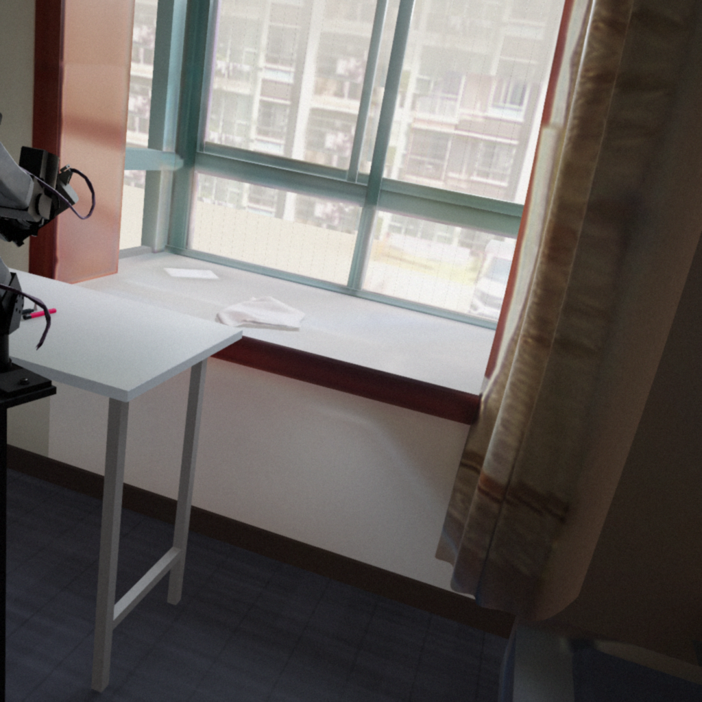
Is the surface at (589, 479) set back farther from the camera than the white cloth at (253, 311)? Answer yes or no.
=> no
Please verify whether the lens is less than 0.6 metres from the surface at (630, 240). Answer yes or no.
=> no
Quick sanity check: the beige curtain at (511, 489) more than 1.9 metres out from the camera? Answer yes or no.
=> no
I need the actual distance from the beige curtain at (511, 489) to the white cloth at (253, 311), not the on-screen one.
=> about 0.92 metres
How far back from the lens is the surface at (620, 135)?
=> about 1.23 metres
